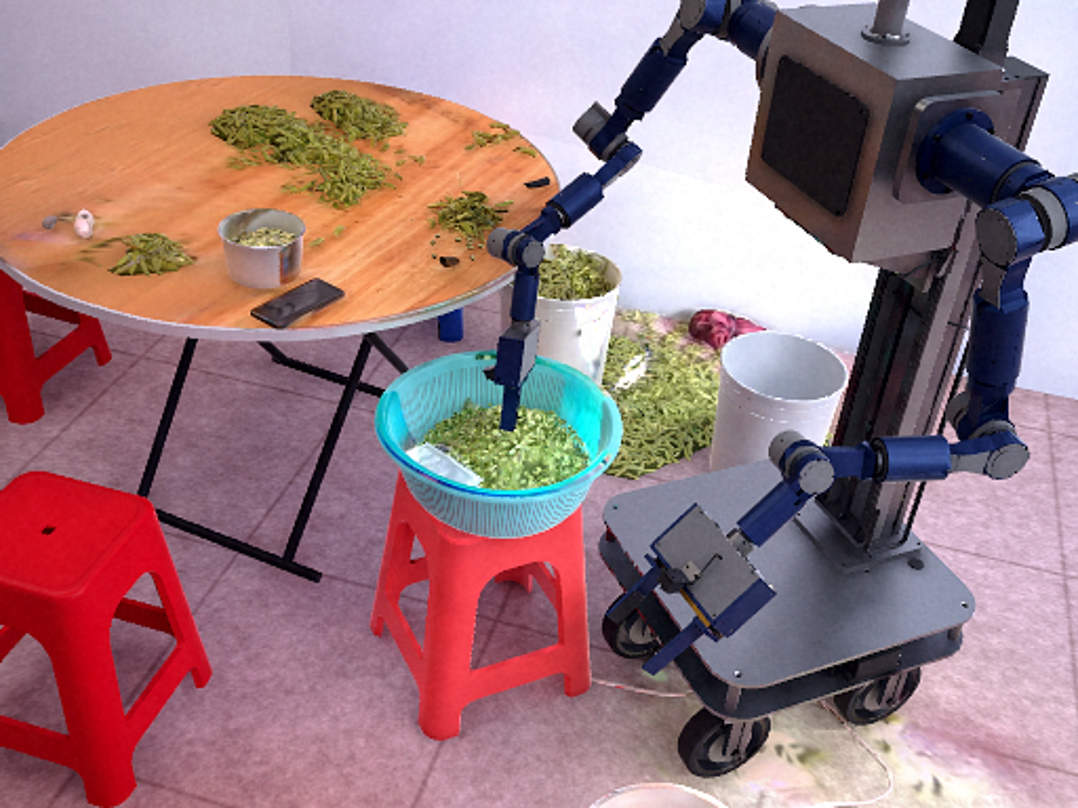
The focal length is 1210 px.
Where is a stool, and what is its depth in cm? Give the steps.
Position in the image: (436, 672)
Edge pixels: (375, 597), (589, 637)
Size in the image = √((589 − 375)² + (637 − 597)²) = 218 px
True size ≈ 43.6 cm
Depth = focal length × true size / size in the image = 1210 × 43.6 / 218 = 242.0 cm
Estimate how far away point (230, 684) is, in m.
2.353
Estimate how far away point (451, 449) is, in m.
2.191
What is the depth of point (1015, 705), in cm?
246.1
